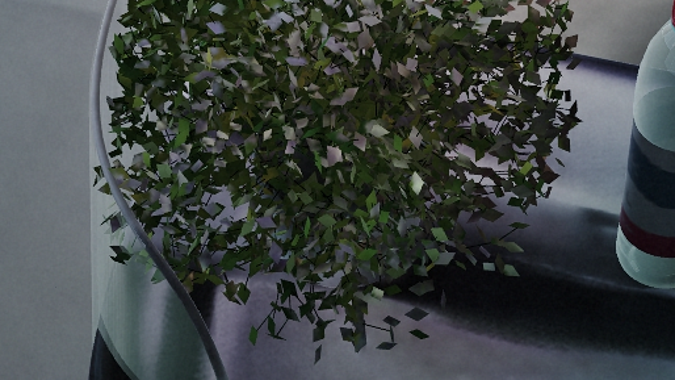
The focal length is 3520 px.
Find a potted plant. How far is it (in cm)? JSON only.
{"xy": [327, 157], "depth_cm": 208.3}
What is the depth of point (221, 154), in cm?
215.8
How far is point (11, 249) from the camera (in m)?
3.27
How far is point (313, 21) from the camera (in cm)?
210.5
